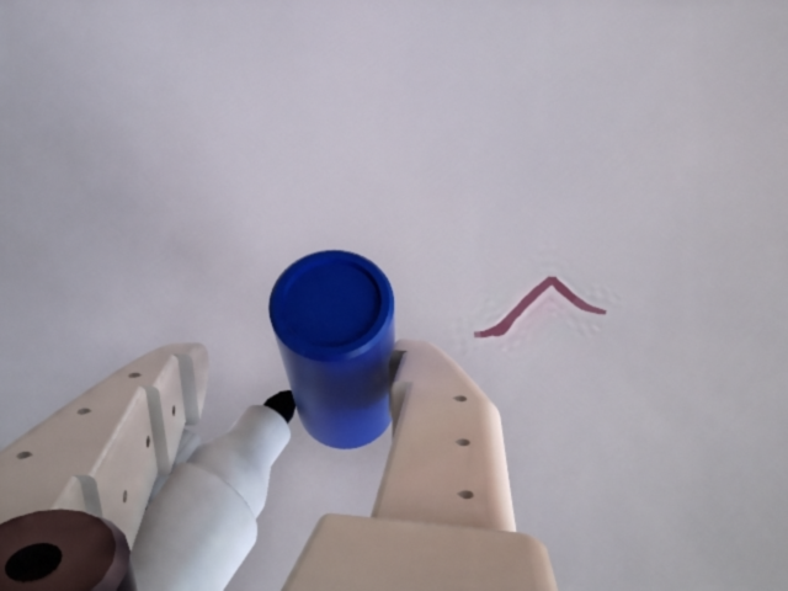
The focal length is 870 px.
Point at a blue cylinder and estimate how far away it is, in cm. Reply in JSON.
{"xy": [335, 377], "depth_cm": 11.4}
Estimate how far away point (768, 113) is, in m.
0.210
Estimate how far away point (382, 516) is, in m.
0.085
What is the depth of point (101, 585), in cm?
4.1
